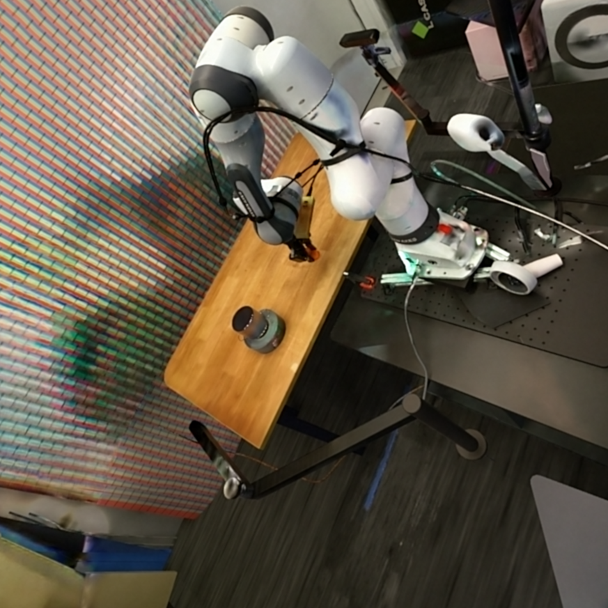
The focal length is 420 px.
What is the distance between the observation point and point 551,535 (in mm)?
865

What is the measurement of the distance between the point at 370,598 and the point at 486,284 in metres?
1.258

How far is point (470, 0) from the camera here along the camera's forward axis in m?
2.178

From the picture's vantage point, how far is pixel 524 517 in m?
1.423

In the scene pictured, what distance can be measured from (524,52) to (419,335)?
74.41 inches

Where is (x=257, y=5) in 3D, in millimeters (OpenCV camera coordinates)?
(-238, -1518, 2093)

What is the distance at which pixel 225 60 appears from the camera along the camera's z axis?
68.0cm

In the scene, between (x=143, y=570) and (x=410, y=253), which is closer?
(x=410, y=253)

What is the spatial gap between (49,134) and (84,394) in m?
0.958

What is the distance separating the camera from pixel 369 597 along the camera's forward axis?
158.3 cm

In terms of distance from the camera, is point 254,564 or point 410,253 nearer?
point 410,253

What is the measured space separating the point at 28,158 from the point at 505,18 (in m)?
1.439

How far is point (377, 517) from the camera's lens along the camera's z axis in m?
1.685

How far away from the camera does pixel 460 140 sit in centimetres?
94.4

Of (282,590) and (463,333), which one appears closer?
(463,333)

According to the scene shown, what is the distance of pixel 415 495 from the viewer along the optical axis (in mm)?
1640

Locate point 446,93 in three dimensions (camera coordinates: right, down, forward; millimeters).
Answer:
(849, -1256, 2483)
